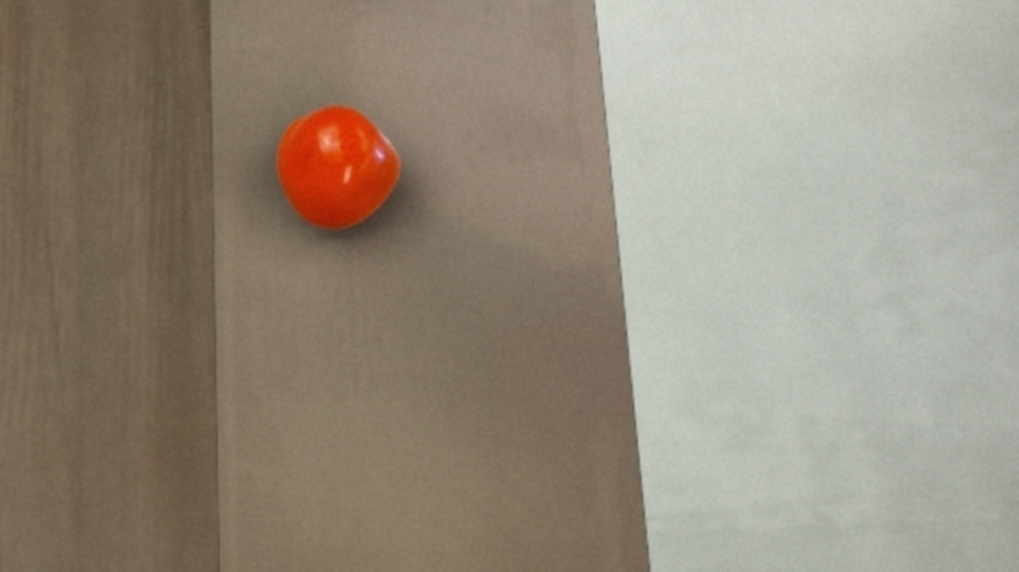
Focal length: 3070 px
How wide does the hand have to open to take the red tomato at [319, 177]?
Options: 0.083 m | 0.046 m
0.046 m
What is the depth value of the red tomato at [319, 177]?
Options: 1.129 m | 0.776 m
1.129 m
